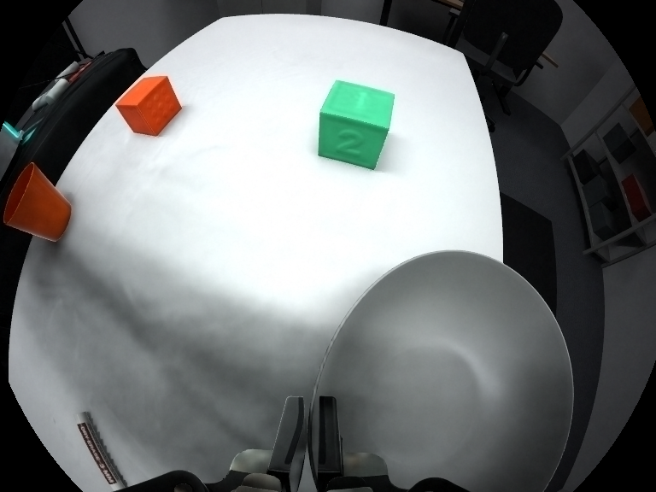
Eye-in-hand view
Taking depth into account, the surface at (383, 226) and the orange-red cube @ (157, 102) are 28 cm apart.
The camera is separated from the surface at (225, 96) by 24 cm.
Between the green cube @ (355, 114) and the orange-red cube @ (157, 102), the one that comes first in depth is the green cube.
